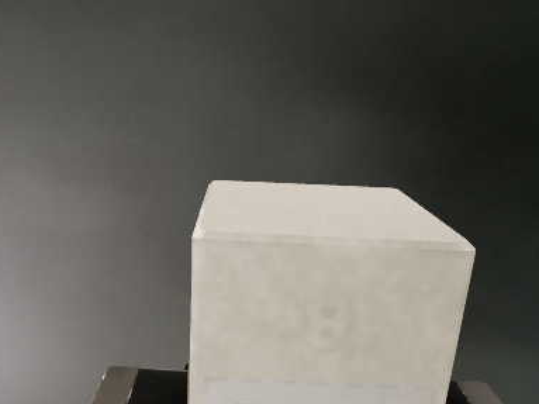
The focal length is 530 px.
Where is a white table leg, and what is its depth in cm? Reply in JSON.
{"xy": [335, 387], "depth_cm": 6.0}
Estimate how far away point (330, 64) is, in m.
0.127
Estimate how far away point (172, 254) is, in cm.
14.4
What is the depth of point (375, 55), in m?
0.127
